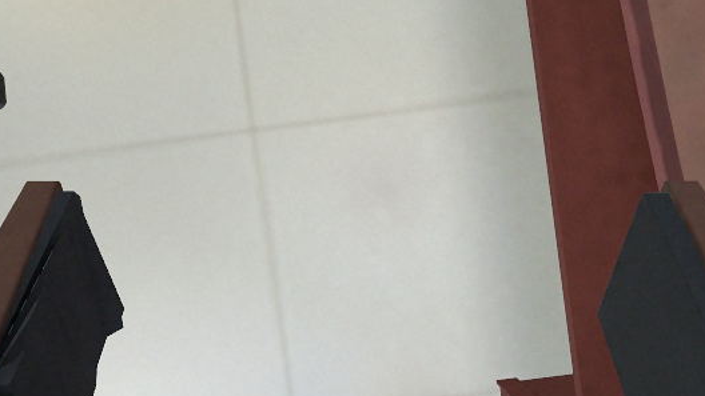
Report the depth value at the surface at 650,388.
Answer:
about 3.8 inches
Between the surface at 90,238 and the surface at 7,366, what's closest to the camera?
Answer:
the surface at 7,366
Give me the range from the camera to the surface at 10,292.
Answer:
about 3.2 inches
